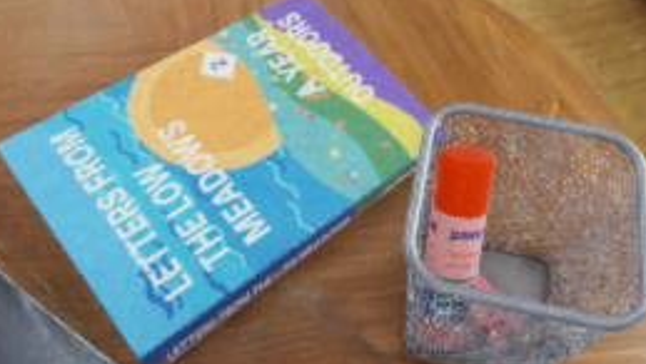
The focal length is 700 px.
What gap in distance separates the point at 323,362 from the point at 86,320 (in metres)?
0.14

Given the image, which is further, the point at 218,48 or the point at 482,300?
the point at 218,48

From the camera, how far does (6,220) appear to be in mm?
441

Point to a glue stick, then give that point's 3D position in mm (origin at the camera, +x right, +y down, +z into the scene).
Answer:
(445, 243), at (61, 30, 358)

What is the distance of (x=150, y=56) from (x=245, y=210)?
18.5cm

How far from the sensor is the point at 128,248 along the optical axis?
1.240ft

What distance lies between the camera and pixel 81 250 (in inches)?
14.73

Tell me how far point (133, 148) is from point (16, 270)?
104 mm

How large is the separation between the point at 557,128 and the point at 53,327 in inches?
28.90

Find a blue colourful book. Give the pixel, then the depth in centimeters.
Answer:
[255,173], 41.5 centimeters

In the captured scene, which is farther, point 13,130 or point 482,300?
point 13,130

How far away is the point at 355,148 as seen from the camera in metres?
0.43

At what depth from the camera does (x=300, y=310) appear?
1.362ft

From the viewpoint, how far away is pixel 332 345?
404 mm

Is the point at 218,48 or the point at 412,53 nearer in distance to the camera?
the point at 218,48

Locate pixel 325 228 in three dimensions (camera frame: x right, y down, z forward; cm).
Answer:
(0.1, 2.6, 40.7)

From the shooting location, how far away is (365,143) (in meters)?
0.44

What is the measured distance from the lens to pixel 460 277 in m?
0.36

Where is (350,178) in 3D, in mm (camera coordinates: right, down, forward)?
(16, -3, 422)
